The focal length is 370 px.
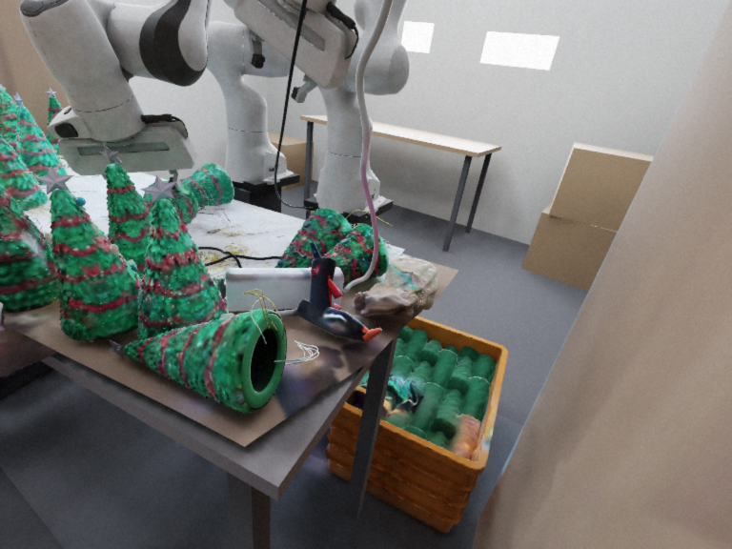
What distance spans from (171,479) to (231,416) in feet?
2.935

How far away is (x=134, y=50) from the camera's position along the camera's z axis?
52.5 cm

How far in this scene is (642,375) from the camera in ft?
1.165

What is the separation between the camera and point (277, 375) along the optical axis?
41.0cm

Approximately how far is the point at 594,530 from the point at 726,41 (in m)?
0.574

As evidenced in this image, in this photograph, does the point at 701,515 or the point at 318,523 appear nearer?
the point at 701,515

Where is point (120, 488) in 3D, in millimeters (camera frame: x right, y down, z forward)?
(-671, 585, 999)

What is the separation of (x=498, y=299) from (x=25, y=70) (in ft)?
7.370

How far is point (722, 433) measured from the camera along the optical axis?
8.98 inches

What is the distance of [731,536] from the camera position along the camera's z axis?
19.7 centimetres

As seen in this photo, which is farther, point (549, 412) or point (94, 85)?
point (549, 412)

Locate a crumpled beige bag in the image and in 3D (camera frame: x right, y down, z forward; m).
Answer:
(406, 273), at (0.070, -0.002, 0.632)

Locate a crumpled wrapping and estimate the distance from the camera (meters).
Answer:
(383, 300), 0.528 meters

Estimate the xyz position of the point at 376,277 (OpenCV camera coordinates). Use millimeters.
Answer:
(21, 6, 694)

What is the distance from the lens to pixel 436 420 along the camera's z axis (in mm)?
1019

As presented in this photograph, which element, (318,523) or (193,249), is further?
(318,523)

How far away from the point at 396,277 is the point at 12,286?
515mm

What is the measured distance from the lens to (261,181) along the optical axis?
1.070m

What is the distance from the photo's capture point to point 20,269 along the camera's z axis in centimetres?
45.3
